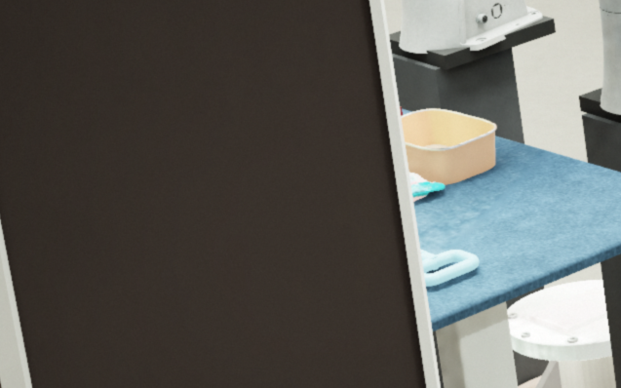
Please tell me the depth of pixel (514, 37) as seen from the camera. 424 cm
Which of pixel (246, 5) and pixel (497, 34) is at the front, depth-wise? pixel (246, 5)
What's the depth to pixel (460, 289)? 336 cm
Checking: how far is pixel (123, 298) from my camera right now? 309 cm
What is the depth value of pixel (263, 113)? 303 cm
